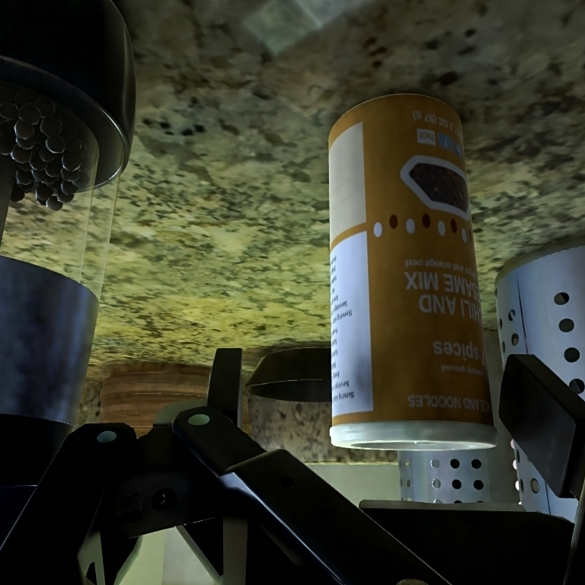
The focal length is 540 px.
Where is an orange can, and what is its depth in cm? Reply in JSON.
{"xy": [377, 225], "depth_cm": 16.2}
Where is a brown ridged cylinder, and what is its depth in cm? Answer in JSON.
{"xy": [136, 388], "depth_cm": 59.6}
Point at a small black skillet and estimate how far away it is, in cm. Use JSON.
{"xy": [269, 378], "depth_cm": 51.1}
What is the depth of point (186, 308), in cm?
40.9
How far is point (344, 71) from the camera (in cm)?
16.9
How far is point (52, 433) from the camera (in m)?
0.111
